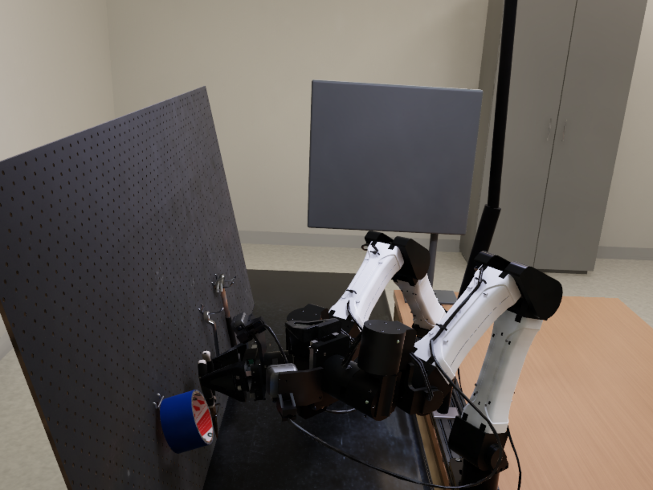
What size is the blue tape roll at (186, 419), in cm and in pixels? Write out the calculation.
Real size ≈ 8.2 cm
Opposite edges: (178, 394), (194, 448)
Size in pixels = √((194 − 178)² + (448 − 394)²) = 56 px
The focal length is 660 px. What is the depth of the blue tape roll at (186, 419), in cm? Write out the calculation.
Distance = focal length × real size ÷ size in pixels = 660 × 8.2 ÷ 56 = 96.6 cm
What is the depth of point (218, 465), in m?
1.19
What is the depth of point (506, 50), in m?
1.11
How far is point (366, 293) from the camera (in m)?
1.19
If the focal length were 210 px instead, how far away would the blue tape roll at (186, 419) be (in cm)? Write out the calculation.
Distance = focal length × real size ÷ size in pixels = 210 × 8.2 ÷ 56 = 30.7 cm
